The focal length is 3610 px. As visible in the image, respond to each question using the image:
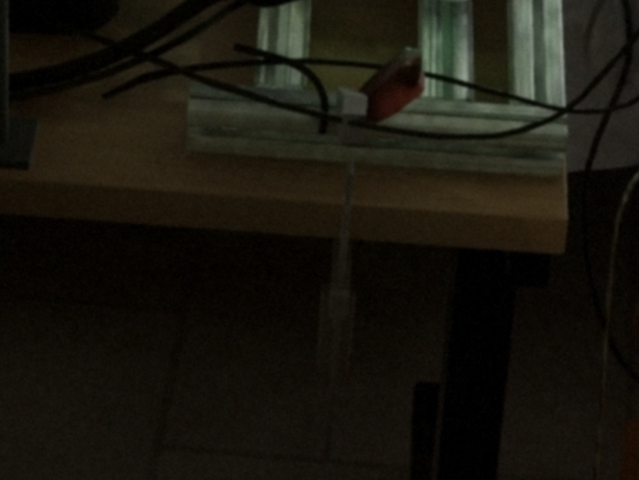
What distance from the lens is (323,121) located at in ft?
8.44

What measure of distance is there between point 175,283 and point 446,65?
1080 mm

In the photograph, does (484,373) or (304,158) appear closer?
(304,158)

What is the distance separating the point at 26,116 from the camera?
2.63 metres

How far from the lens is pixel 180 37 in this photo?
2632 millimetres

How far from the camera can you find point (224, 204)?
101.13 inches

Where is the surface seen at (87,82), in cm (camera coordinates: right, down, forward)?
(-16.8, -11.5, 262.7)

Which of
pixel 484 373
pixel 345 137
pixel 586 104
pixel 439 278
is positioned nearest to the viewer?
pixel 345 137

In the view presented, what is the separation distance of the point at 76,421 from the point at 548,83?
3.295ft

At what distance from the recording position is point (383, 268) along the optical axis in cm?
375.7

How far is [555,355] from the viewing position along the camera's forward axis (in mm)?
3643

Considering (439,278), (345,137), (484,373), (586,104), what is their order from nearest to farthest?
(345,137) → (484,373) → (586,104) → (439,278)

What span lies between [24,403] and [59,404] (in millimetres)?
34

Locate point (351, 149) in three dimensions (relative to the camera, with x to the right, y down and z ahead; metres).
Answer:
(0.023, -0.065, 2.600)

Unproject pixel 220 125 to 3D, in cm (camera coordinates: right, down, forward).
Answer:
(-7.1, -8.2, 259.2)

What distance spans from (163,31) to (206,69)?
0.04 meters

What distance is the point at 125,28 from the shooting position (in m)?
2.74

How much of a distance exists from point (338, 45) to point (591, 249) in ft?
3.63

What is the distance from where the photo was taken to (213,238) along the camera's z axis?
3788 millimetres

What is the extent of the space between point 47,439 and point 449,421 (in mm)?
628

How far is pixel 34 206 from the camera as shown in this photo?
257.5 centimetres
